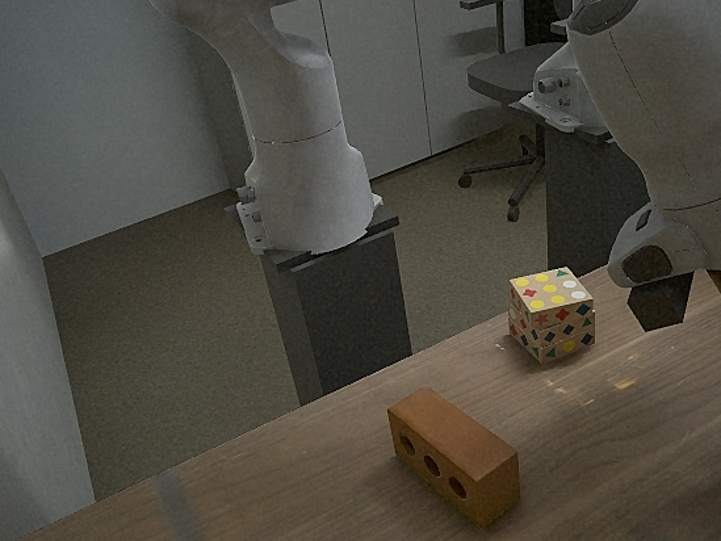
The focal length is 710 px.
Depth check: is the wooden puzzle cube seen at <553, 309> in front of the brown block seen at <470, 483> from the camera's point of view? Answer: no
How much farther from the viewer is point <227, 348> than point <720, 159>? Roughly is fine. Answer: Compared with point <720, 159>, point <227, 348> is farther from the lens by 1.84 m.
Quick one: depth of point <648, 61>? Roughly is fine. Answer: The distance between the camera and point <648, 61> comes out to 0.38 m.
Which of point <68, 402> and point <61, 419> is the camera farther from? Answer: Between point <68, 402> and point <61, 419>, the more distant from the lens is point <68, 402>.
closer to camera: point <248, 91> or point <8, 414>? Answer: Of point <248, 91> and point <8, 414>, the one in front from the camera's view is point <248, 91>.
Estimate the real-world distance between the brown block seen at <470, 483> and the wooden puzzle cube seen at <553, 309>. Roughly is fine. Answer: The segment joining the brown block seen at <470, 483> and the wooden puzzle cube seen at <553, 309> has a length of 0.19 m.
